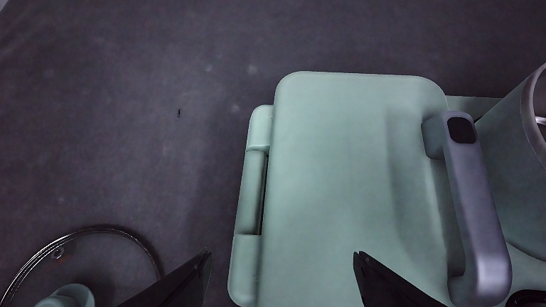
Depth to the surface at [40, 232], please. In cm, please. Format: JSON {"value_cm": 30.2}
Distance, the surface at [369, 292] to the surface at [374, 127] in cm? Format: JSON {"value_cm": 17.1}
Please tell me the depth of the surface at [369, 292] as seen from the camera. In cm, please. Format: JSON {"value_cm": 10.5}
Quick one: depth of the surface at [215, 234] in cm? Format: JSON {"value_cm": 29.8}
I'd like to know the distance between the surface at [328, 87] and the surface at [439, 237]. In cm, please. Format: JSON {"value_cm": 15.9}
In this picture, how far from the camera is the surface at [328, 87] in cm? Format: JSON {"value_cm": 26.9}
